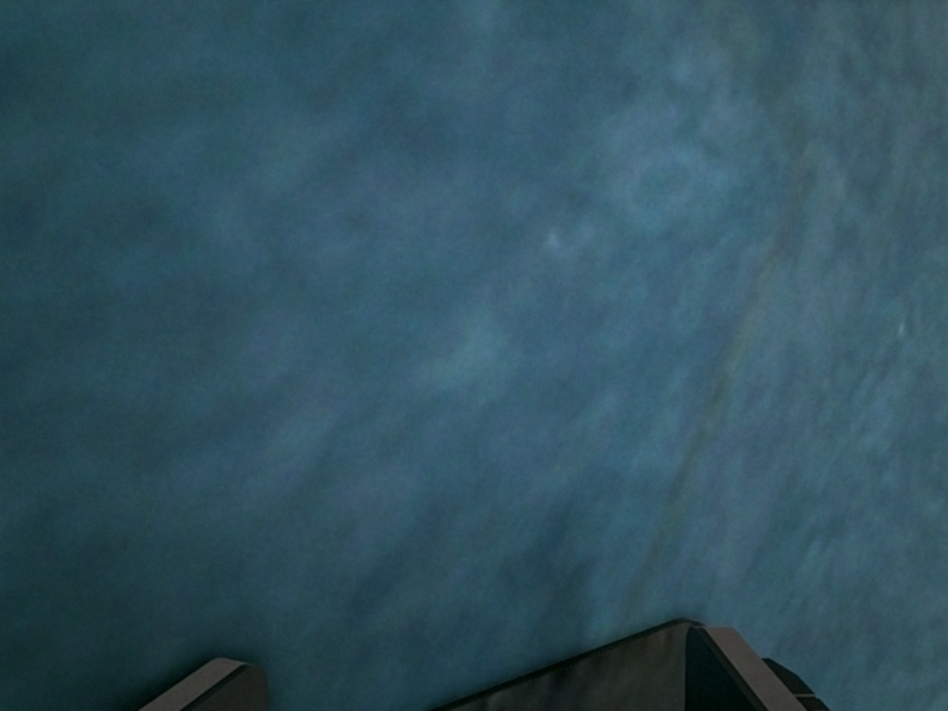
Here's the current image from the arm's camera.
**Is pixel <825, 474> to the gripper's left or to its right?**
right

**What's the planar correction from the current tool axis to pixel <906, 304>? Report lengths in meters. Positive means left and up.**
[-0.162, +0.071]

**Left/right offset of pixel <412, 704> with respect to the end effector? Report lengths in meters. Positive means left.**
+0.012

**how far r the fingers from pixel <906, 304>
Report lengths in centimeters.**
21.8

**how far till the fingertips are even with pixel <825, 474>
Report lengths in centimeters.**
9.1

